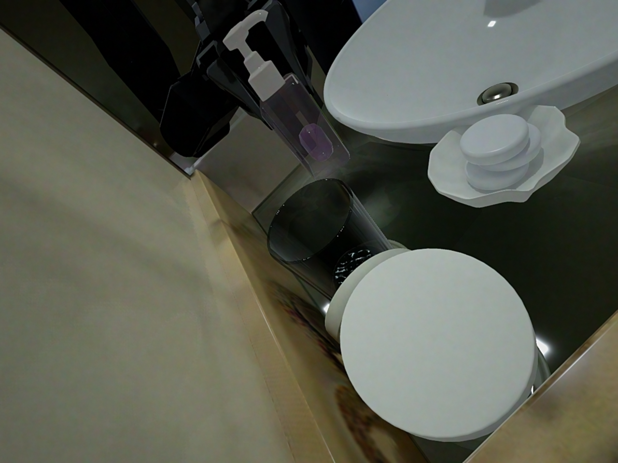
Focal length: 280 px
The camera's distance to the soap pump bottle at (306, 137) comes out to 256 mm.
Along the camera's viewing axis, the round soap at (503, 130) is 206 mm out.
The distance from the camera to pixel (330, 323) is 179 mm.
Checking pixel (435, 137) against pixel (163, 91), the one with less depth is pixel (435, 137).
